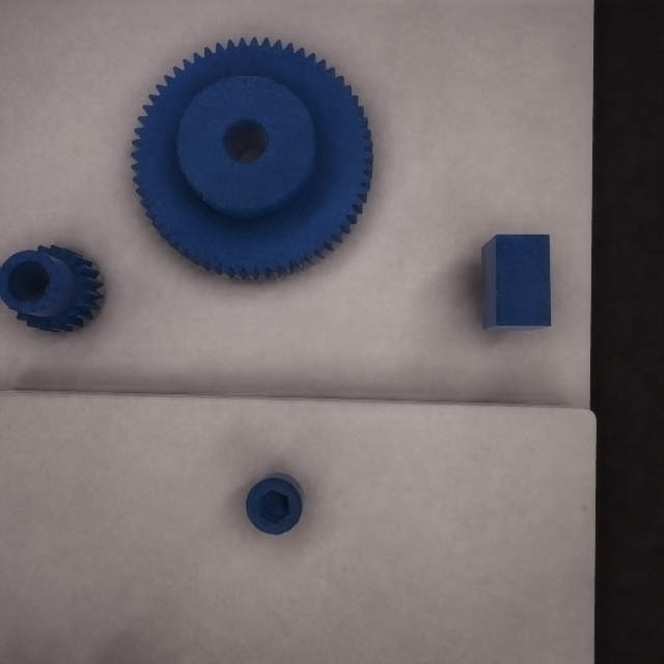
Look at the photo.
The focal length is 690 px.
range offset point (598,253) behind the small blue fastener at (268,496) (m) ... 0.030
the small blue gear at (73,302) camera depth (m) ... 0.176
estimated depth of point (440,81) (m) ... 0.186
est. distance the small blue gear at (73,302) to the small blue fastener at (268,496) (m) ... 0.071
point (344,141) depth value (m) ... 0.176
